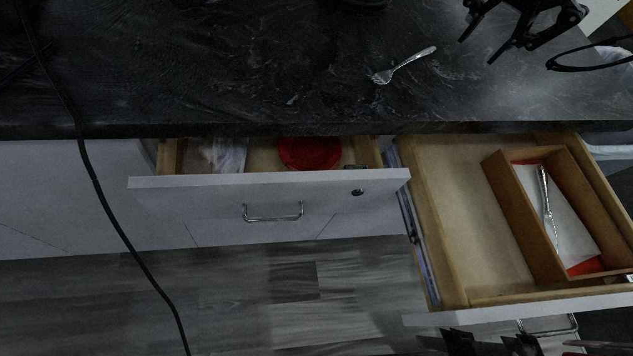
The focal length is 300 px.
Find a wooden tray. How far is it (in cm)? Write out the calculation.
Location: (595, 214)
Edges: (513, 236), (597, 197)
Apparent span = sqrt((597 - 513)**2 + (236 - 197)**2) = 93 px
Physical span ~ 17.3 cm
Distance = focal length * physical span / apparent span = 300 * 17.3 / 93 = 55.8 cm
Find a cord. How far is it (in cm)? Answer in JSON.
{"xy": [111, 218], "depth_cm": 45.3}
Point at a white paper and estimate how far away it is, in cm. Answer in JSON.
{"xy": [583, 247], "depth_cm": 56.8}
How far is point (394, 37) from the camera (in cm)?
56.6
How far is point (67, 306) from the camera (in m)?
1.063
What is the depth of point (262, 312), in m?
1.126
